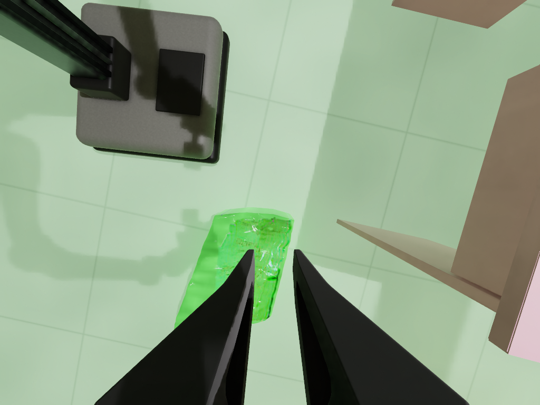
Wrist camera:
**Question:** For the log: distance between the surface at [491, 7] and the surface at [505, 225]? Answer in centimeters. Return JSON.
**Answer:** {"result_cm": 103.4}

**Question:** please estimate depth for the surface at [103, 99]
Answer in centimeters. Return JSON.
**Answer:** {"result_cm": 73.2}

**Question:** Camera distance of the surface at [171, 80]? Answer in centimeters. Return JSON.
**Answer:** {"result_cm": 71.9}

**Question:** The surface at [491, 7] is it farther from camera than the surface at [486, 202]? Return JSON.
**Answer:** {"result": true}

